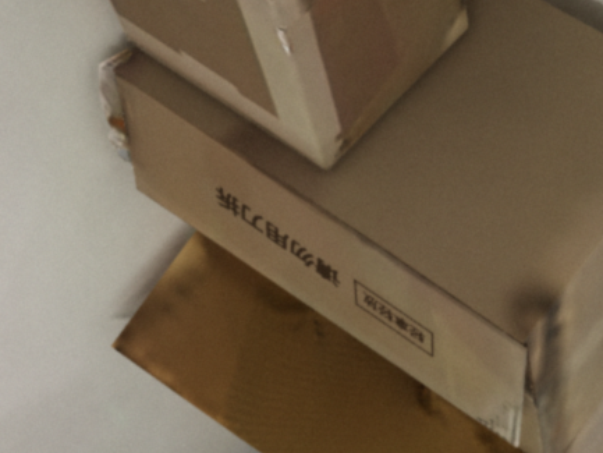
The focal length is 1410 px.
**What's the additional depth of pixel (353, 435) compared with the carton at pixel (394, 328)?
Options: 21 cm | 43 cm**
21 cm

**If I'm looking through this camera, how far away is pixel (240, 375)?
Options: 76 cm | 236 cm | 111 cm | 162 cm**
162 cm

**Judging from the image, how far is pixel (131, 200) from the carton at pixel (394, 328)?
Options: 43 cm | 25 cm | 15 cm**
43 cm

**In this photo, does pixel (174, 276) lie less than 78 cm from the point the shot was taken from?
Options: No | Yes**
No

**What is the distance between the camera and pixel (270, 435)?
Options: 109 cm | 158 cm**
158 cm

